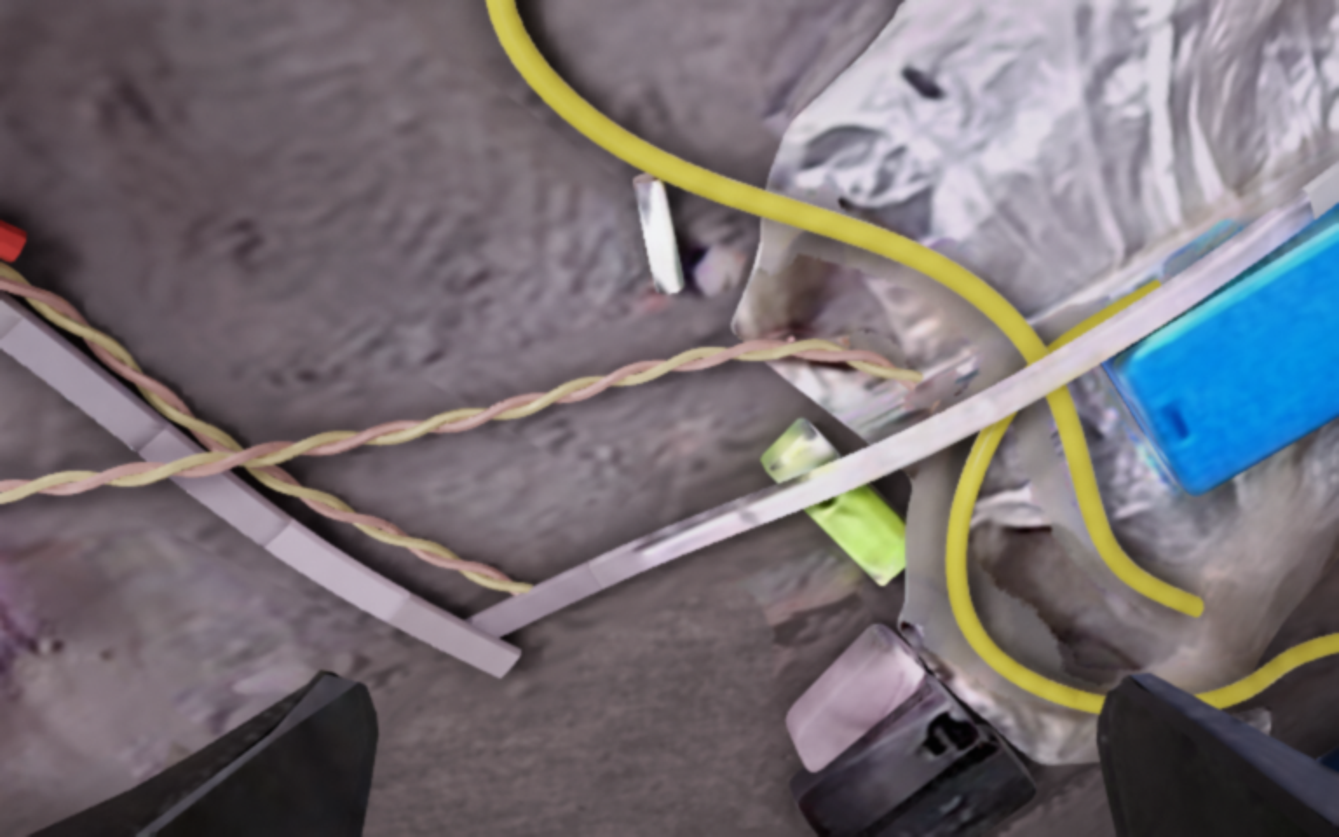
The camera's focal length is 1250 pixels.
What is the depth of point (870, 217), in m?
0.38
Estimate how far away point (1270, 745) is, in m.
0.12
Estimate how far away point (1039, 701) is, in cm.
45.0
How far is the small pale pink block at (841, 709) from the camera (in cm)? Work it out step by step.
True size ~ 5.7 cm
Endpoints: (798, 753), (906, 645)
Size in the image = sqrt((906 - 798)**2 + (753 - 645)**2) = 153 px
Depth = focal length * true size / size in the image = 1250 * 5.7 / 153 = 46.6 cm
